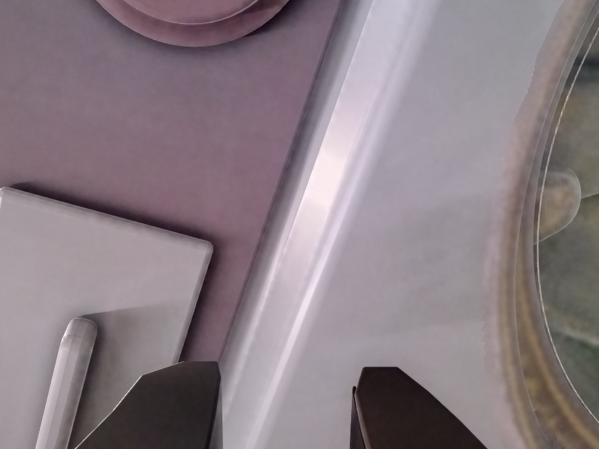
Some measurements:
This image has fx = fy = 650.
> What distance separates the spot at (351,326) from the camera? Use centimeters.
The spot at (351,326) sits about 14.7 centimeters away.
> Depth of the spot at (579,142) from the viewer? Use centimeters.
Its depth is about 25.2 centimeters.
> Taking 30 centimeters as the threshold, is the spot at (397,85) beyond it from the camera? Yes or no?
No
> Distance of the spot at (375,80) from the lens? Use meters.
That's 0.133 meters.
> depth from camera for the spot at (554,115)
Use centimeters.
It's about 24.7 centimeters away.
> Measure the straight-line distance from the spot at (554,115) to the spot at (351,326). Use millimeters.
I'd say 144 millimeters.
